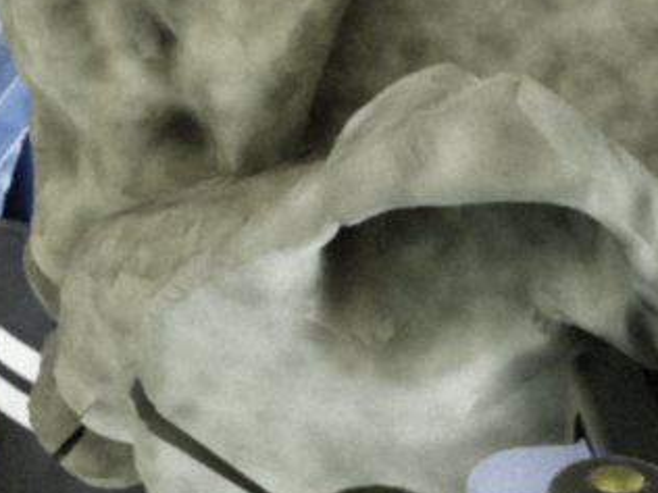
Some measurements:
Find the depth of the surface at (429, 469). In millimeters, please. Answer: approximately 164 millimeters
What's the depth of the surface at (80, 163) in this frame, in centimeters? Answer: approximately 25.5 centimeters
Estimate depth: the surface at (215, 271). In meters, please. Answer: approximately 0.152 meters
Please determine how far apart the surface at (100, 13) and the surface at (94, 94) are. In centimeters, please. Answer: approximately 1.3 centimeters
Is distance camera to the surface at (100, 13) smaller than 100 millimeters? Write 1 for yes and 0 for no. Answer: 0
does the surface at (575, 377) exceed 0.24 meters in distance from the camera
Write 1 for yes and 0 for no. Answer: 0
